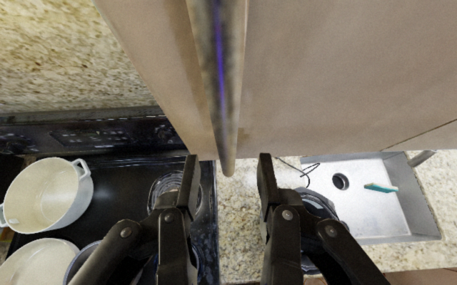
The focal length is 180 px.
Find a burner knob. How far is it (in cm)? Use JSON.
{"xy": [11, 147], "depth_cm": 55.9}
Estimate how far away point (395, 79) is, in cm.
10.4
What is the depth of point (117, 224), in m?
0.082
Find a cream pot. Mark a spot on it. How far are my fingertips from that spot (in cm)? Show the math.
Where the fingertips would meet: pixel (228, 160), depth ≈ 12.7 cm
Cream pot: pixel (58, 194), depth ≈ 71.9 cm
Ahead = object depth − fingertip depth = 71.9 − 12.7 = 59.2 cm
Right of the fingertips ≈ -67.8 cm
Down from the fingertips ≈ 19.7 cm
Distance = √(ahead² + right² + down²) = √(59.2² + (-67.8)² + 19.7²) = 92.1 cm
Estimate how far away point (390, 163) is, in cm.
95.1
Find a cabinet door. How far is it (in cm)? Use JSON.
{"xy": [449, 135], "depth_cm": 19.7}
